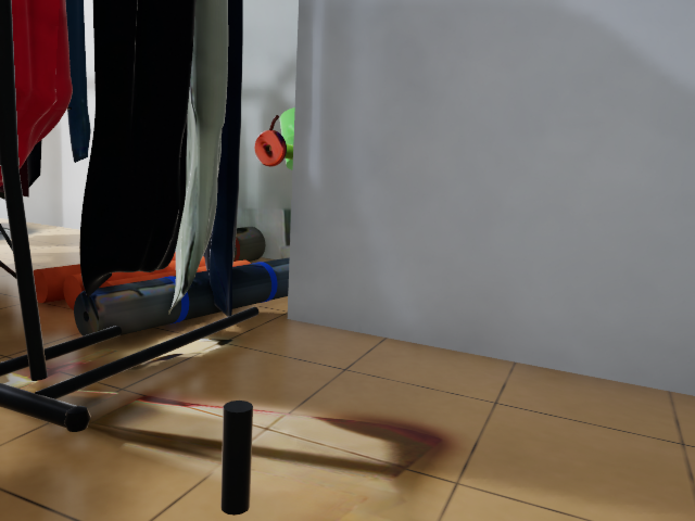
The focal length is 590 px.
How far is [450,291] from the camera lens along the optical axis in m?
1.345

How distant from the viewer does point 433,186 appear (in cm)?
132.5

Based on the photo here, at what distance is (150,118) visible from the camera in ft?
3.811

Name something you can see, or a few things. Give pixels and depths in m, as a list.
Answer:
- black hanging cloth (146, 214): 1.180 m

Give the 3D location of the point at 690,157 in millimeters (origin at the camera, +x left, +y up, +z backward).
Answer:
(-650, 195, -1119)

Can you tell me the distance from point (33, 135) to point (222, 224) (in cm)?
47.3

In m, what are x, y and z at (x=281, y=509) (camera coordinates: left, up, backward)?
(0.082, -0.309, -0.732)

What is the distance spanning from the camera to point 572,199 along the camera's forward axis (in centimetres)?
121.2

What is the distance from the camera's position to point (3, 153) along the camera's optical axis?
0.840 metres

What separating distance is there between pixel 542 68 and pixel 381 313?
644 mm

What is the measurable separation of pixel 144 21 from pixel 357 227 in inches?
24.74

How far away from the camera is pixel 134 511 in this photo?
0.711 metres

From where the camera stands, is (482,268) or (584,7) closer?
(584,7)

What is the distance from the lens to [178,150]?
1220 mm

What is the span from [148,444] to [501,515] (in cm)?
50.5

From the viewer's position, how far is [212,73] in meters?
1.247

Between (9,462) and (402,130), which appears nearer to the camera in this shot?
(9,462)

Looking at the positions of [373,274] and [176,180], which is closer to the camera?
[176,180]
